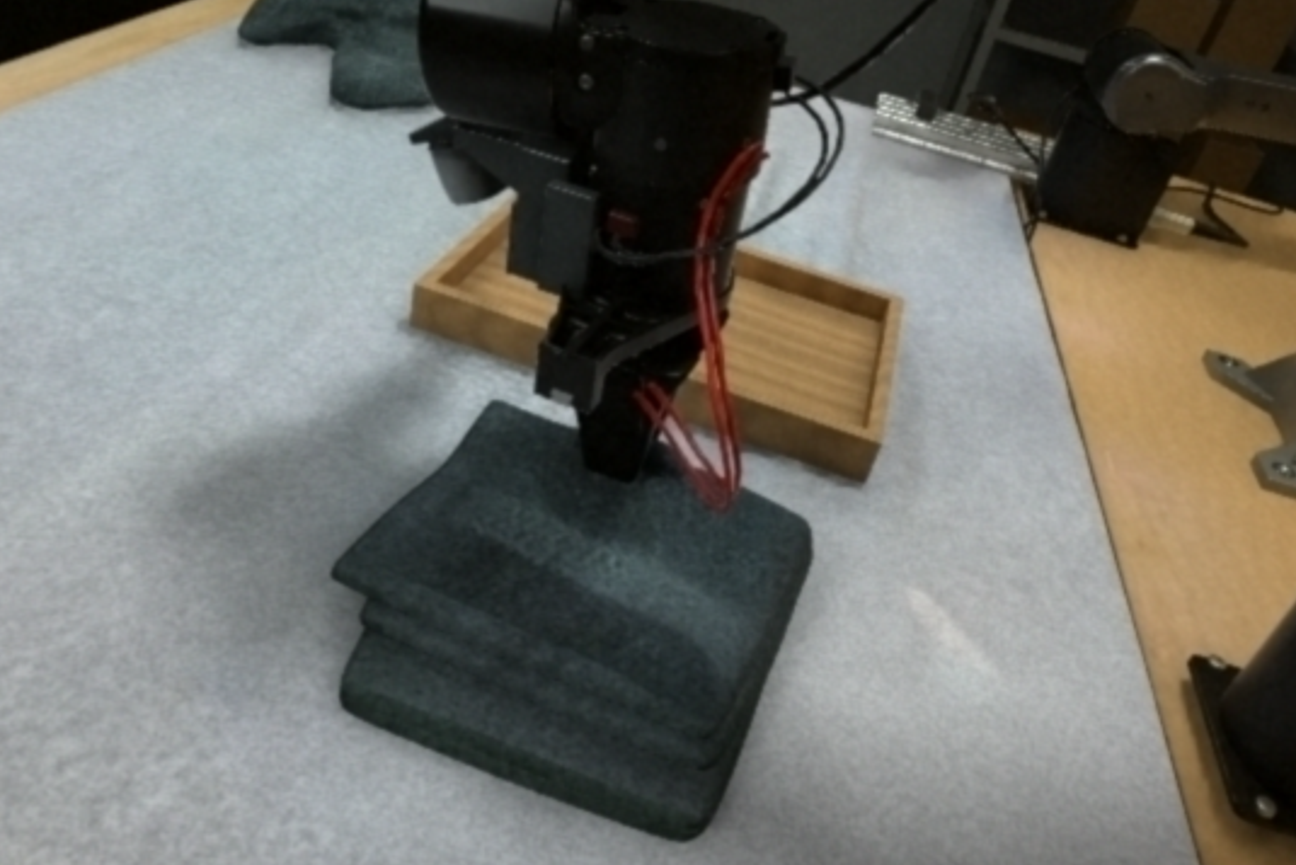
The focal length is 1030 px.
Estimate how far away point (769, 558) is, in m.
0.402
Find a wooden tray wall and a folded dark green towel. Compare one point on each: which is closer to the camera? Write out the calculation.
Wooden tray wall: at (778, 430), depth: about 49.2 cm
Folded dark green towel: at (648, 614), depth: about 37.1 cm
Comparison: 37.1 < 49.2
Answer: folded dark green towel
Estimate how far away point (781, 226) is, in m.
0.728
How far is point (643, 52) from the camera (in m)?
0.304
